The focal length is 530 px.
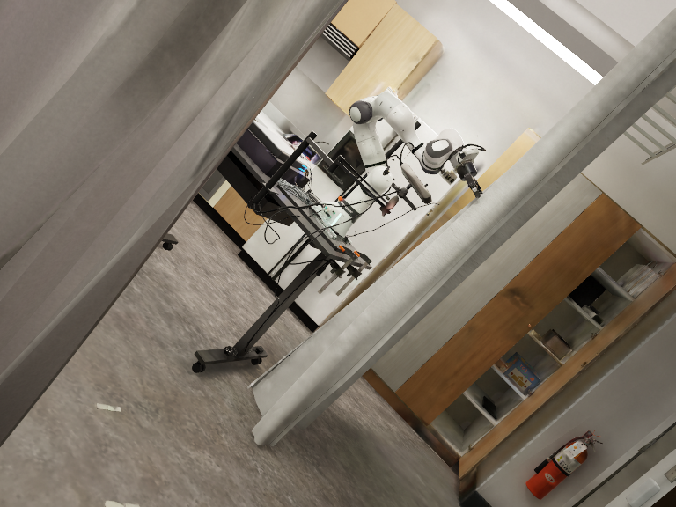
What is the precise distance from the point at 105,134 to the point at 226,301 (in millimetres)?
2592

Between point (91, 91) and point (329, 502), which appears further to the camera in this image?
point (329, 502)

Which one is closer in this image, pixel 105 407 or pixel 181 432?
pixel 105 407

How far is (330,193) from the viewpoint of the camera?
12.910 feet

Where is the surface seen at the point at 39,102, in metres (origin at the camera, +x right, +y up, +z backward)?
(-0.540, 0.273, -0.965)

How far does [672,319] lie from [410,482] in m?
1.837

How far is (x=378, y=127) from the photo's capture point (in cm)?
384.1

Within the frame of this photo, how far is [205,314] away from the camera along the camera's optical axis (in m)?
3.024

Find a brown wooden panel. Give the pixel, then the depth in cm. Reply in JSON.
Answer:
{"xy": [523, 412], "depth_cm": 356.7}

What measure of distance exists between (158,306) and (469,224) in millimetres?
1601

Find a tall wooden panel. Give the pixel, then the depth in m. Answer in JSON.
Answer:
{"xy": [546, 285], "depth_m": 3.687}

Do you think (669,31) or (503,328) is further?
(503,328)

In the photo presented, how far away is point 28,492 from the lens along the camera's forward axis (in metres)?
1.459

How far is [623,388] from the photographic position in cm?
323.8

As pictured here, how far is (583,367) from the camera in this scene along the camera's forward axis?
10.991 ft

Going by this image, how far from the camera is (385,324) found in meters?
2.250

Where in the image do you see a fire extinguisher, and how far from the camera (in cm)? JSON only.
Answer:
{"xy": [547, 470], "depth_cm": 326.6}

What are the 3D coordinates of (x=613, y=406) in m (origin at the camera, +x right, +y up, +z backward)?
(1.676, -0.931, -3.254)

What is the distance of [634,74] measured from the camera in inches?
78.72

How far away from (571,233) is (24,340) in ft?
11.291
